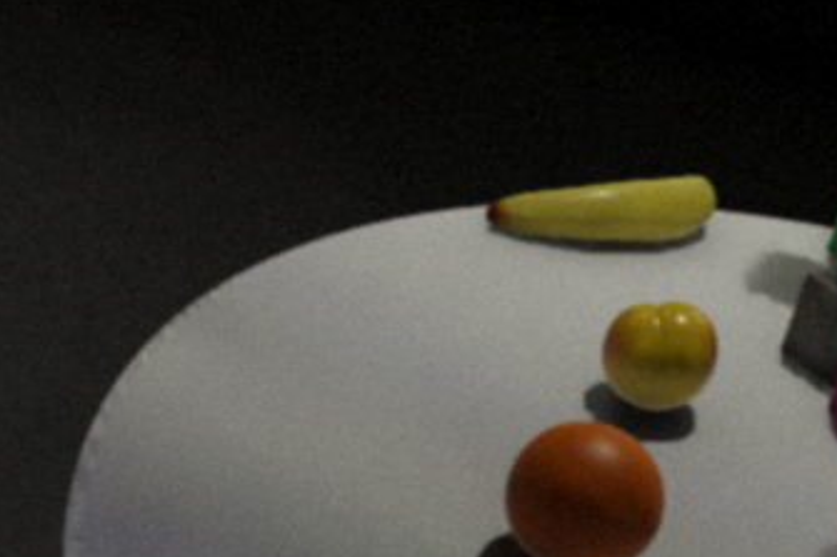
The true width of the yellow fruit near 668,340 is 6.1 cm.
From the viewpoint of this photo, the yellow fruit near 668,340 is 89.6 cm away.
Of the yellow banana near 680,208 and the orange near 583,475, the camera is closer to the orange.
